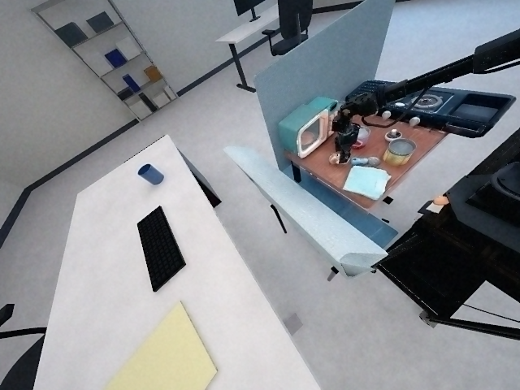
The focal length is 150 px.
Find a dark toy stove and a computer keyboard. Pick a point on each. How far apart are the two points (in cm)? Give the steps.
Dark toy stove: pixel (455, 107), depth ≈ 50.7 cm
Computer keyboard: pixel (153, 233), depth ≈ 65.9 cm
Difference in the image plane ≈ 118.5 cm
Depth difference = 65.9 − 50.7 = 15.2 cm
Total distance = √(difference in the image plane² + depth difference²) = √(118.5² + 15.2²) = 119.5 cm
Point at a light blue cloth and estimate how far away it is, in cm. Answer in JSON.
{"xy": [367, 180], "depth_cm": 49.9}
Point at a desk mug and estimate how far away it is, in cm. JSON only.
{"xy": [150, 176], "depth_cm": 81.9}
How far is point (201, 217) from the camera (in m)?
0.652
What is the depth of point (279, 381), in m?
0.339
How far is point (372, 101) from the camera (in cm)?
33.7
